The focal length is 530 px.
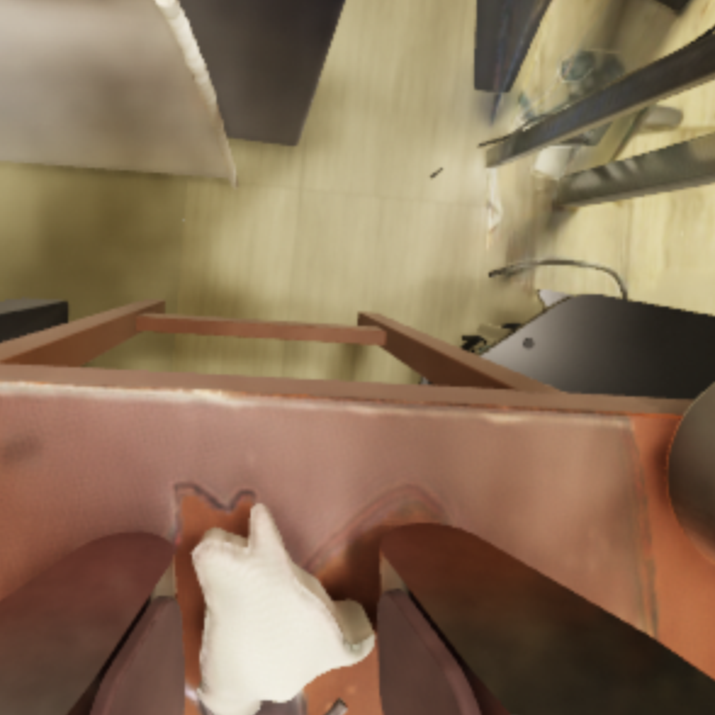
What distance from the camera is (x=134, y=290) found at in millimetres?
788

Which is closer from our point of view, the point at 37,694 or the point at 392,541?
the point at 37,694

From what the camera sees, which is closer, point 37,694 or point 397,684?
point 37,694

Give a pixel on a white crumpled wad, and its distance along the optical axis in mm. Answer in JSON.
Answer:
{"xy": [273, 657], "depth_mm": 103}

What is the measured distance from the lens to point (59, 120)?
0.501m

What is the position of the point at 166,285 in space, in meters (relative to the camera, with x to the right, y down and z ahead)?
(-0.316, -0.122, 0.796)

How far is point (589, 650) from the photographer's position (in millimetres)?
85

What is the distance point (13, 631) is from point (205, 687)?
4.2 centimetres

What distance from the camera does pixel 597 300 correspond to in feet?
2.164

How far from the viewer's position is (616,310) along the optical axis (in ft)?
2.185

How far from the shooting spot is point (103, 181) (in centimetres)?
74.4

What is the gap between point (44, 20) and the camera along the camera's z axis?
0.292 metres

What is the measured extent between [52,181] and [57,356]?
52.4 cm

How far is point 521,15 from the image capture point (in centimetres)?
81.7

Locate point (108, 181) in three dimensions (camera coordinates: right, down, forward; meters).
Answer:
(-0.400, -0.284, 0.746)

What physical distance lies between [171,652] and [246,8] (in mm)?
408

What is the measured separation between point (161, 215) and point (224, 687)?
78.6 centimetres
